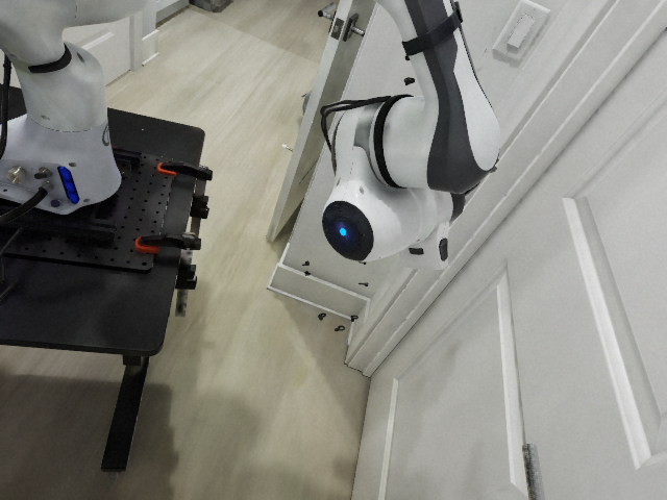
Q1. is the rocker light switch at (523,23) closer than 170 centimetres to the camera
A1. Yes.

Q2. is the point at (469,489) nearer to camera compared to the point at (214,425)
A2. Yes.

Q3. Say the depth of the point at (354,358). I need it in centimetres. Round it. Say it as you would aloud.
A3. One hundred fifty-eight centimetres.

